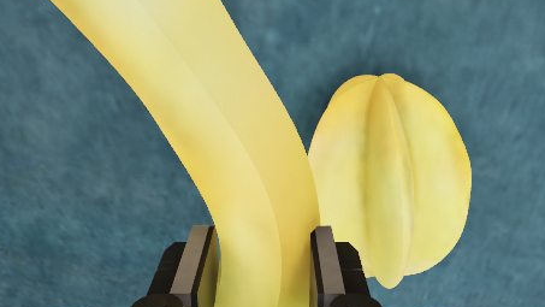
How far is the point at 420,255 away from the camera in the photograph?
22.4 cm

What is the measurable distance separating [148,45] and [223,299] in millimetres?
75

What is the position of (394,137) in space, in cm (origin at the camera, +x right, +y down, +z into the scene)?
(4.3, -0.6, 19.1)

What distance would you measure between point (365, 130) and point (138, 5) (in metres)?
0.116

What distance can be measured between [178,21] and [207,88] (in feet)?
0.056

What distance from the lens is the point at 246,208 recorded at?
144 millimetres

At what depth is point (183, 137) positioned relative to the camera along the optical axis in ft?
0.461

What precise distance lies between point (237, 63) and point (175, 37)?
0.019 meters

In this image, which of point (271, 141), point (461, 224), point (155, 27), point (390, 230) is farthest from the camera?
point (461, 224)

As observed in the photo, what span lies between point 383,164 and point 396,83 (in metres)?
0.038

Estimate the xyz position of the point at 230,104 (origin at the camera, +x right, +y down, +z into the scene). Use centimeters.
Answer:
(-1.1, -1.2, 13.5)

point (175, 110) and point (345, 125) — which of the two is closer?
point (175, 110)

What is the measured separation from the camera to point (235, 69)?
13.7 cm

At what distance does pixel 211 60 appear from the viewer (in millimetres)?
132

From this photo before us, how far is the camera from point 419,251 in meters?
0.223

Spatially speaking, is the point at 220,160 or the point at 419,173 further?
the point at 419,173

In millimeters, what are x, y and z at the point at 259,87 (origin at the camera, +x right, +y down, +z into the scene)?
(-4, -18, 143)

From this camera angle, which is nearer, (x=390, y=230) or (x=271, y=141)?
(x=271, y=141)

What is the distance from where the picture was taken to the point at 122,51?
12.9cm

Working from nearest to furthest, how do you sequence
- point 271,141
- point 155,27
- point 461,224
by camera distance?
point 155,27
point 271,141
point 461,224

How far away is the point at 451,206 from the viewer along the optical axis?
0.213m

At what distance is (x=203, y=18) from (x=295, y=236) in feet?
0.205

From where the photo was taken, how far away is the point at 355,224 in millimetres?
217
